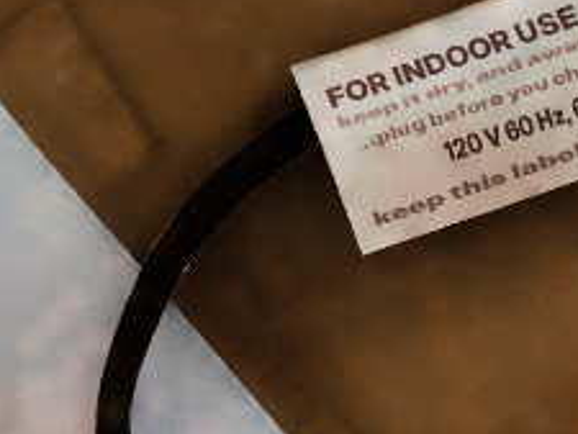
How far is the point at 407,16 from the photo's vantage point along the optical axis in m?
0.282

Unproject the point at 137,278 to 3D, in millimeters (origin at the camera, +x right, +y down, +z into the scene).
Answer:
(-24, 10, 288)

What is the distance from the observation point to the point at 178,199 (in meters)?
0.291

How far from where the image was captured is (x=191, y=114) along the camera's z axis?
0.939ft

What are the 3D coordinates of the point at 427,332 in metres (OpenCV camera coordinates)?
(0.023, 0.019, 0.304)

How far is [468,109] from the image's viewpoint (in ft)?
0.864

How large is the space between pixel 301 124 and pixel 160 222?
0.029 m

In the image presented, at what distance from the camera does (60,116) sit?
11.21 inches

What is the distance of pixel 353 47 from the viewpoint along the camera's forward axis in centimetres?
27.6

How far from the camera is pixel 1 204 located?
0.288 metres

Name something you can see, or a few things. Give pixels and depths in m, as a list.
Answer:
- power cord [445, 114]: 0.263 m

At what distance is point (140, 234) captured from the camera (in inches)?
11.55
